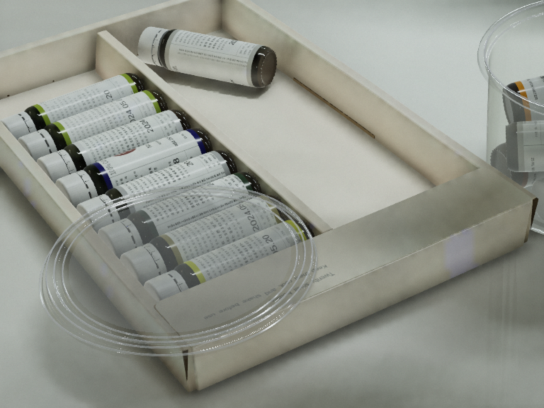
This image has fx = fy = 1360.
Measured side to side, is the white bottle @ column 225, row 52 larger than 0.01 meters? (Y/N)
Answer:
Y
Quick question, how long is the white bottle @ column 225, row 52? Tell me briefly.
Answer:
Taking its longest dimension, the white bottle @ column 225, row 52 measures about 0.068 meters.
